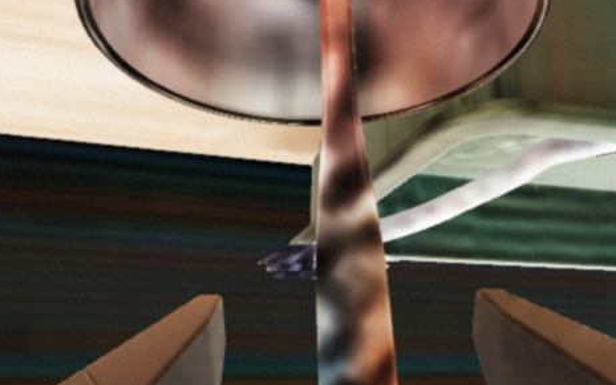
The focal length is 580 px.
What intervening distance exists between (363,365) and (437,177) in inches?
13.68

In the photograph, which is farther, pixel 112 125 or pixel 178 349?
pixel 112 125

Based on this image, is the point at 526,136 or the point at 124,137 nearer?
the point at 526,136

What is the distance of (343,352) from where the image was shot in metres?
0.132

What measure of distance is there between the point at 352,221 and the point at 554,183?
0.406 metres

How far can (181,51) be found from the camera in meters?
0.121

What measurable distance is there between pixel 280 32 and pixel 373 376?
8.2 cm

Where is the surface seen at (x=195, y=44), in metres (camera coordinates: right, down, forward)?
(-0.024, -0.031, 0.124)

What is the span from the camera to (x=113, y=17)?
102 millimetres

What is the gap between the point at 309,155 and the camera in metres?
0.458

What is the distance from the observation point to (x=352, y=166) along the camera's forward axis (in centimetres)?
12.8

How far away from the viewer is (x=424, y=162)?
228 mm

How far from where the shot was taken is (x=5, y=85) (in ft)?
1.125

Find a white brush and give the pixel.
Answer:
(449, 205)

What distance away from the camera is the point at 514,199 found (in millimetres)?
478

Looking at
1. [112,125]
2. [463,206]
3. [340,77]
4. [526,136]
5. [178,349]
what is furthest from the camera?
[112,125]

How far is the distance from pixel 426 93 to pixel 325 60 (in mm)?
23

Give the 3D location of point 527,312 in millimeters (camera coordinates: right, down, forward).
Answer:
(35, 19, 91)
